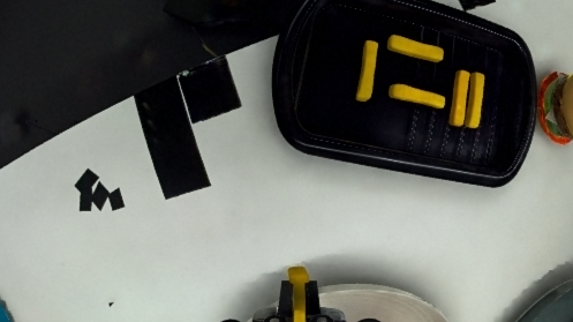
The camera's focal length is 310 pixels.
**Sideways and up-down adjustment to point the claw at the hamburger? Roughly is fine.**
Right: 26 cm, up: 10 cm.

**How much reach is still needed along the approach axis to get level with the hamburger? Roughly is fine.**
7 cm.

